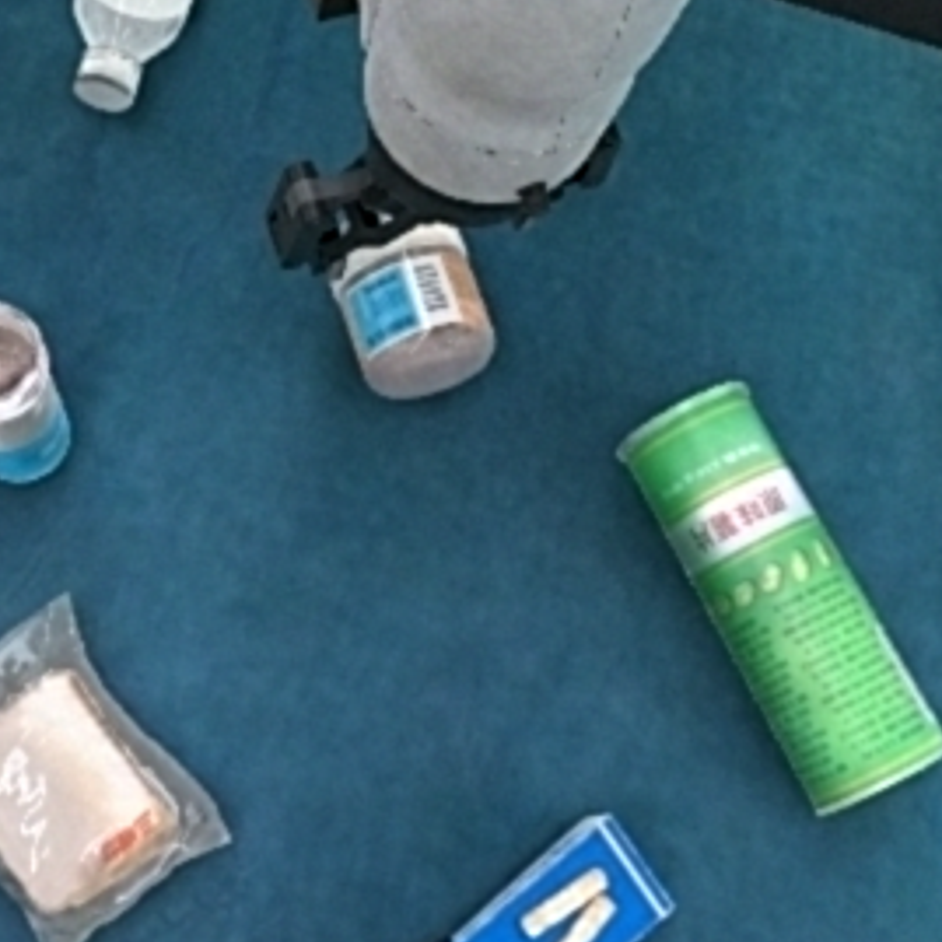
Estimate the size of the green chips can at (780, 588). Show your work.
Physical size: about 18.8 cm
Opposite edges: (686, 413), (888, 787)
Size in pixels = sqrt((888 - 686)^2 + (787 - 413)^2) = 425 px
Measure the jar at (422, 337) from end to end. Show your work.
Physical size: about 7.7 cm
Opposite edges: (394, 252), (440, 391)
Size in pixels = sqrt((440 - 394)^2 + (391 - 252)^2) = 146 px
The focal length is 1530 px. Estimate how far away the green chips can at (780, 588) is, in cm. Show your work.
Distance = focal length * physical size / size in pixels = 1530 * 18.8 / 425 = 67.7 cm
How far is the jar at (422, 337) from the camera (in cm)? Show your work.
Distance = focal length * physical size / size in pixels = 1530 * 7.7 / 146 = 80.7 cm
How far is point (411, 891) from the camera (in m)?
0.699
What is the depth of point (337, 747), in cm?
72.2
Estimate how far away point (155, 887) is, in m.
0.688
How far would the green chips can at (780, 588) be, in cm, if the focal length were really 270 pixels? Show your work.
Distance = focal length * physical size / size in pixels = 270 * 18.8 / 425 = 11.9 cm
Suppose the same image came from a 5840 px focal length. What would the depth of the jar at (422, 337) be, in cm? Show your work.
Distance = focal length * physical size / size in pixels = 5840 * 7.7 / 146 = 308.0 cm
